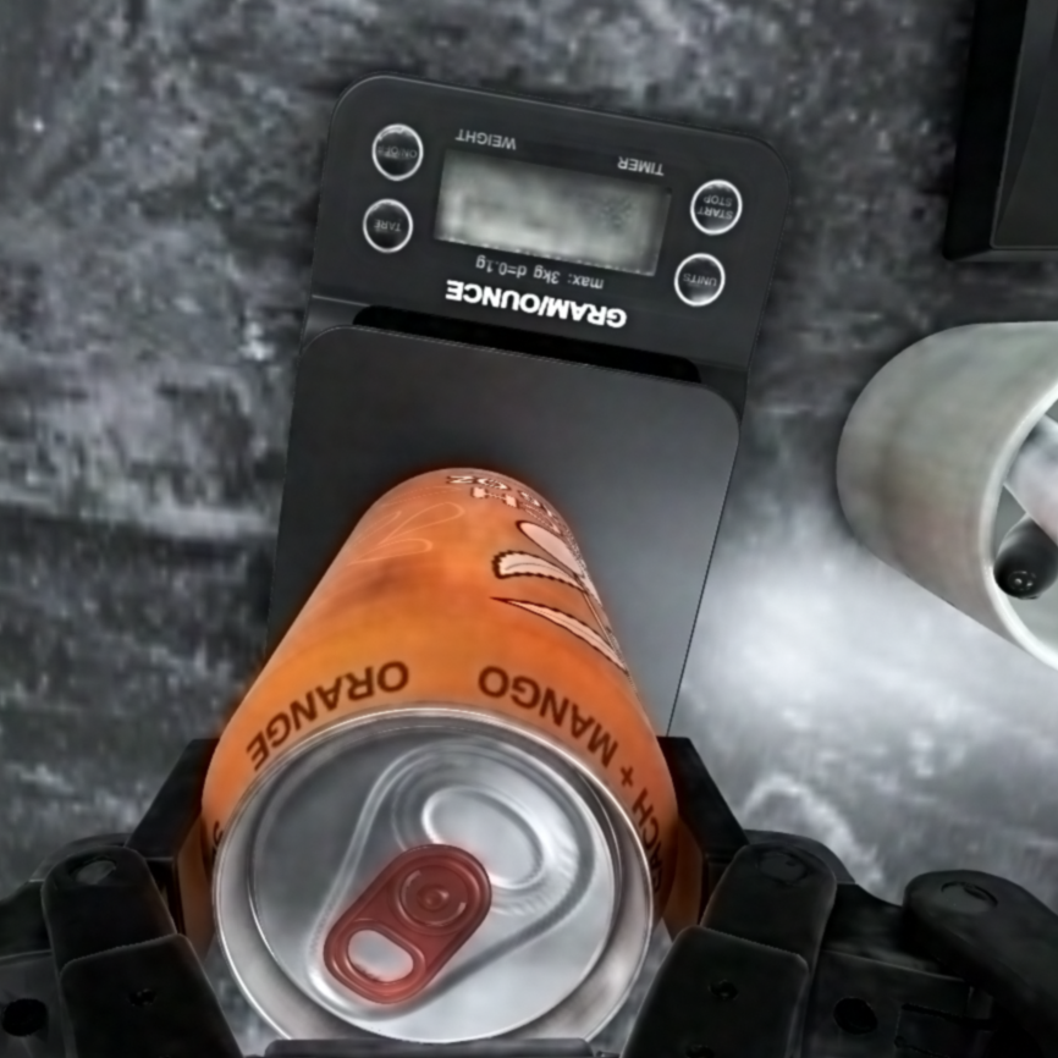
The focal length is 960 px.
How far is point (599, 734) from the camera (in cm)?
11.8
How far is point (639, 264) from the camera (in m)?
0.274
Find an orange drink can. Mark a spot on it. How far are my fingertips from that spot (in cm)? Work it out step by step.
Where the fingertips would meet: at (441, 772), depth ≈ 16.2 cm
Orange drink can: at (373, 772), depth ≈ 11.6 cm
Ahead = object depth − fingertip depth = 11.6 − 16.2 = -4.6 cm
Right of the fingertips ≈ -0.8 cm
Down from the fingertips ≈ -0.8 cm
Total distance = √(ahead² + right² + down²) = √((-4.6)² + (-0.8)² + (-0.8)²) = 4.7 cm
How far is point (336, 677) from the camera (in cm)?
11.9
